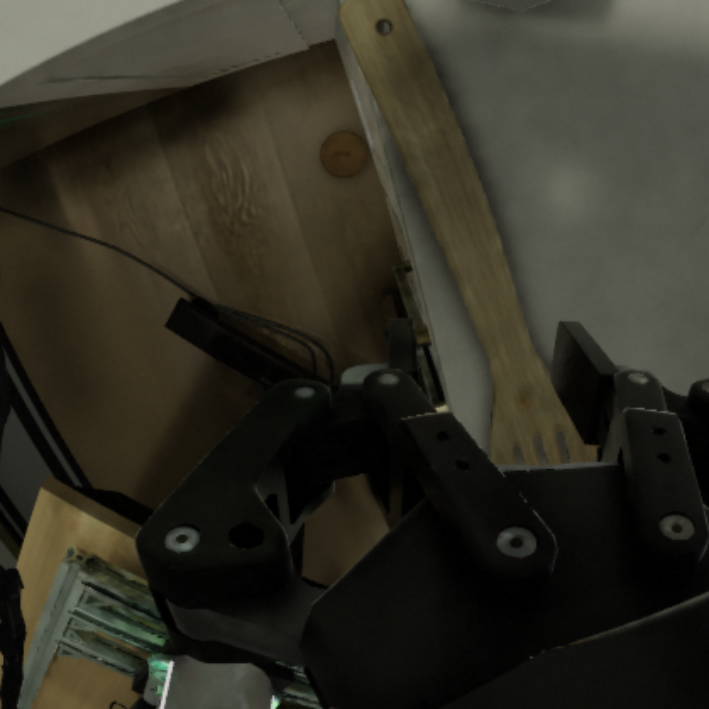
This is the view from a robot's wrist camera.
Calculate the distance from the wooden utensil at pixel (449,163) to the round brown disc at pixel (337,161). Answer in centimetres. 92.2
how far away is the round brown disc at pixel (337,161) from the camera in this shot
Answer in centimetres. 107.8
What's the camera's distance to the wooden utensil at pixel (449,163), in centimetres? 21.4
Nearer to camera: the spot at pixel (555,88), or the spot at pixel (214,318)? spot at pixel (555,88)
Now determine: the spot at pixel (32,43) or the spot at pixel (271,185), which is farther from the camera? spot at pixel (271,185)
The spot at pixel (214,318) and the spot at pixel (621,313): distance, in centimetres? 99.5
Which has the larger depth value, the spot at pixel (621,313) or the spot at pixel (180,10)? spot at pixel (621,313)
